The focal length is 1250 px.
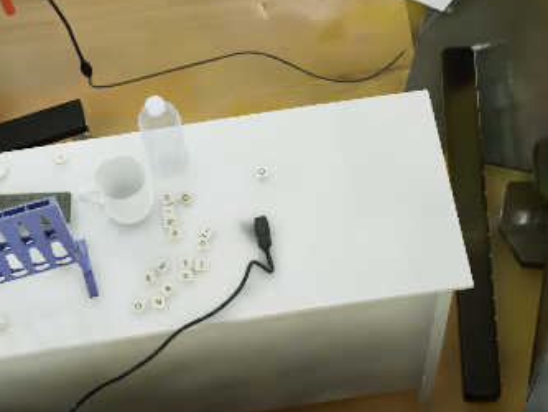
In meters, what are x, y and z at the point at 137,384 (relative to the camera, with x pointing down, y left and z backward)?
(0.308, 0.235, -2.155)

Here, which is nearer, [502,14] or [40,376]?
[40,376]

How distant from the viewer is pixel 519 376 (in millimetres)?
2508

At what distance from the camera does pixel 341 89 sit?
110.80 inches

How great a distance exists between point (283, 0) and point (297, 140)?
937mm

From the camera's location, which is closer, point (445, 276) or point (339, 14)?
point (445, 276)

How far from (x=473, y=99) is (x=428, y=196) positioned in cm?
75.8

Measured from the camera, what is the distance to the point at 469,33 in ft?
9.36

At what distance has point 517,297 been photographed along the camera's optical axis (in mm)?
2581

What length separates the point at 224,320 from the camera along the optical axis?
6.337ft

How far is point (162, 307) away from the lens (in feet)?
6.37

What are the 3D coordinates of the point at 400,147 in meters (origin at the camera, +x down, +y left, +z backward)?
(-0.095, -0.206, -2.050)

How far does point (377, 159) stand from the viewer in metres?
2.04

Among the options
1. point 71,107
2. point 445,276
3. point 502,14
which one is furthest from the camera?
point 502,14

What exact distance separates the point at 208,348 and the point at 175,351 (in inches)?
2.13

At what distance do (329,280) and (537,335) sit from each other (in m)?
0.67

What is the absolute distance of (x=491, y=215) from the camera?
2663 mm
